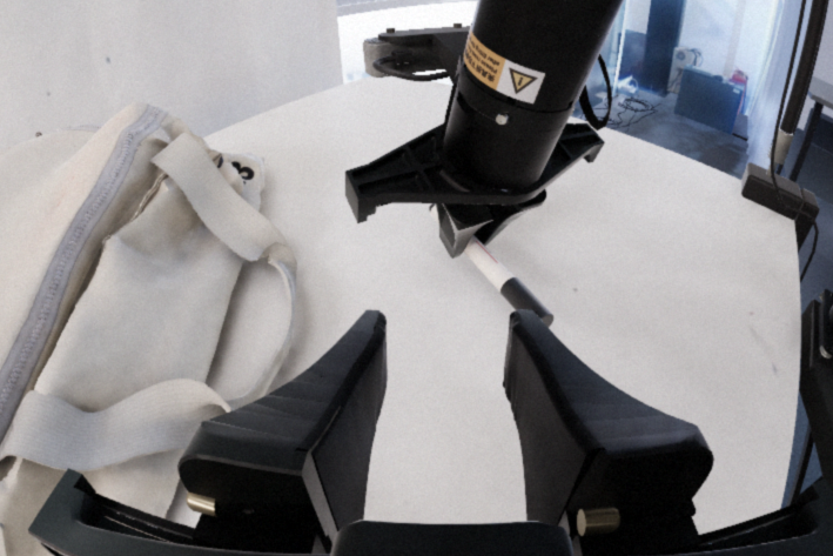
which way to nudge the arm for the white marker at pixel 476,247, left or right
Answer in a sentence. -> Measured against the claw, the white marker at pixel 476,247 lies right.
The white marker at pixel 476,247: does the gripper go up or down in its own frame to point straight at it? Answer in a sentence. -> To aim directly at the white marker at pixel 476,247, the end effector must shift, in its own frame, down.
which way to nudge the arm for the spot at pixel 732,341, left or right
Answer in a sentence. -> Measured against the claw, the spot at pixel 732,341 lies right.
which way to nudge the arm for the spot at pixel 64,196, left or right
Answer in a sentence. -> Measured against the claw, the spot at pixel 64,196 lies left.
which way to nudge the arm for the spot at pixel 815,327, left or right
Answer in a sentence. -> Measured against the claw, the spot at pixel 815,327 lies right.
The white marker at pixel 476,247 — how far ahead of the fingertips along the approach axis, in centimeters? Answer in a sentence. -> The forward distance from the fingertips along the gripper's pointing direction to the white marker at pixel 476,247 is 15.1 cm.
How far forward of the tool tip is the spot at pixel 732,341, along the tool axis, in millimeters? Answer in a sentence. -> Measured along the approach axis, the fingertips are short of the spot at pixel 732,341 by 103 mm.
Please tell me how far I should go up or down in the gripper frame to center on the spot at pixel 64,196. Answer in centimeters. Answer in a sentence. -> In the gripper frame, the vertical correction needed to align with the spot at pixel 64,196 is 2.7 cm up.
